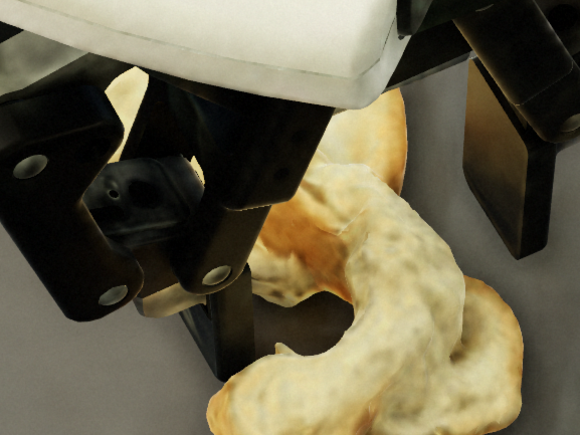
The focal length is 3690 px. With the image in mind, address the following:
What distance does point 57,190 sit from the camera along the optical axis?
1.831 ft

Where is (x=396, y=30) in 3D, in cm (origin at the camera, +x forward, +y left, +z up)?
(44.9, -1.3, 2.3)

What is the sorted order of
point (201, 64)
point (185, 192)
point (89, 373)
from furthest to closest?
point (89, 373), point (185, 192), point (201, 64)

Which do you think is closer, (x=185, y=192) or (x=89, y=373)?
(x=185, y=192)

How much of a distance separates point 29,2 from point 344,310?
221 mm

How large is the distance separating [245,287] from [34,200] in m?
0.066

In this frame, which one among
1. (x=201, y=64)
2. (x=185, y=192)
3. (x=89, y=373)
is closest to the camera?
(x=201, y=64)

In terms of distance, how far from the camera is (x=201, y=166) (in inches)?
23.10

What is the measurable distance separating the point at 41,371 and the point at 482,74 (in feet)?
0.316

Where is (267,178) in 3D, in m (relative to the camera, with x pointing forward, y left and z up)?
(0.577, 0.003, 0.006)

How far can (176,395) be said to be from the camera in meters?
0.652

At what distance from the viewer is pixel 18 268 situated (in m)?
0.667

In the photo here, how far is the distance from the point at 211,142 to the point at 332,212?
0.207 ft

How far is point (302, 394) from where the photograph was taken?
61.6 centimetres

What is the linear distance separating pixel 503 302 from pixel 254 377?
0.054 meters

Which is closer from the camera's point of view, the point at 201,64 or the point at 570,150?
the point at 201,64

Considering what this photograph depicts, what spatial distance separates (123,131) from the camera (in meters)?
0.554

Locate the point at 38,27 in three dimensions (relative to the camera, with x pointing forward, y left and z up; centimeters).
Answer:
(45.2, 3.1, 2.3)

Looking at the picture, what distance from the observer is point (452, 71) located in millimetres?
688

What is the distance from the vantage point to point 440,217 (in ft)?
2.203

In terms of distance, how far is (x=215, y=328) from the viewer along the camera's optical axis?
62.3 centimetres

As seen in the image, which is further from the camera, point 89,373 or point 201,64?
point 89,373

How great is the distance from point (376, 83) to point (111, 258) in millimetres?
144
